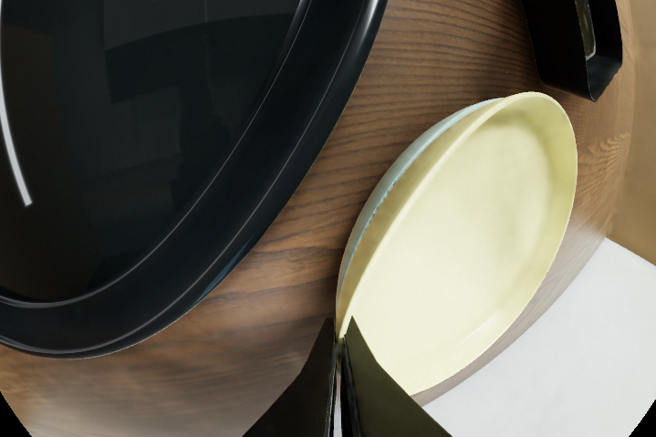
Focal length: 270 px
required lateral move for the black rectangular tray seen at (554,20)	right
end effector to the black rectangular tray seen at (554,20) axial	5.8 centimetres
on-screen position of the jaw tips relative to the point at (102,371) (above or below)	above
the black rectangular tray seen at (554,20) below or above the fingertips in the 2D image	above
